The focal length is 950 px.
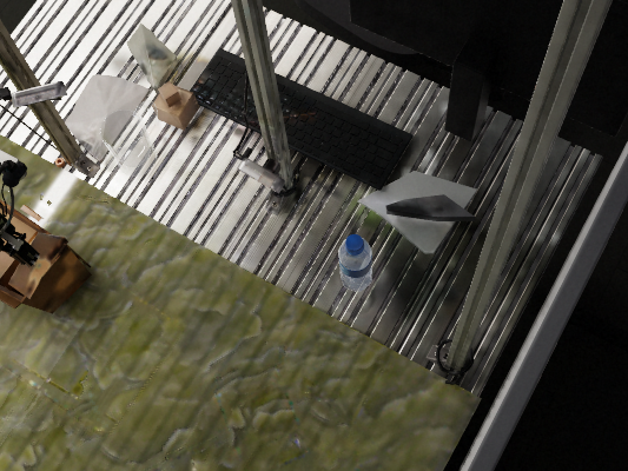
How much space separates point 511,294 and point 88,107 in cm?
92.0

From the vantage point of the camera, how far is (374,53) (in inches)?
91.01

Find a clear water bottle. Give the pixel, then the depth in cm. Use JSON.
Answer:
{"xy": [358, 265], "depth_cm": 163.2}

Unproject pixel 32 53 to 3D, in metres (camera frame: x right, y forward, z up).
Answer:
(-0.599, 2.007, 0.387)

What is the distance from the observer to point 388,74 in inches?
76.14

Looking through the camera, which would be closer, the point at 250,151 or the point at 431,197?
the point at 250,151

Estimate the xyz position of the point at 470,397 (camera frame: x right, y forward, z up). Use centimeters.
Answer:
(27.5, 167.5, -28.5)

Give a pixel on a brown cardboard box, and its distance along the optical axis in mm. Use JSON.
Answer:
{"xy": [54, 263], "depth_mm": 1674}

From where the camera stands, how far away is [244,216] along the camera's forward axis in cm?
184.7

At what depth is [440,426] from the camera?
1.659 meters

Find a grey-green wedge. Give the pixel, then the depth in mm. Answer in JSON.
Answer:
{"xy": [151, 58], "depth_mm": 1941}

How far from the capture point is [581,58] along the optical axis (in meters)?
0.717

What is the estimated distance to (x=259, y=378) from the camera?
171.0cm

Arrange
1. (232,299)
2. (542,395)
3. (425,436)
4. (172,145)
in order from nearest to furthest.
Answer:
1. (425,436)
2. (232,299)
3. (172,145)
4. (542,395)

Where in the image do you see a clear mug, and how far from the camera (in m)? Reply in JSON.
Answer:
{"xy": [123, 132], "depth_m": 1.856}

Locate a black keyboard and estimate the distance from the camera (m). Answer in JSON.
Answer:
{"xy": [342, 130], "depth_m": 1.873}

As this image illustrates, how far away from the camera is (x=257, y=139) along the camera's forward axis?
189.6 centimetres

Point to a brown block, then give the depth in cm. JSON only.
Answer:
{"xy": [172, 108], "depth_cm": 186.7}

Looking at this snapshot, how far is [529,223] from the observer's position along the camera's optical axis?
1806mm

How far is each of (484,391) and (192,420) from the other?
38.97 inches

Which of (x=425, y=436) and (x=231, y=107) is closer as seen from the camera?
(x=425, y=436)

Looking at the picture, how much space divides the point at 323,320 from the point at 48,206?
1.952 feet

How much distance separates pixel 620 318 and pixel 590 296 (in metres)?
0.092
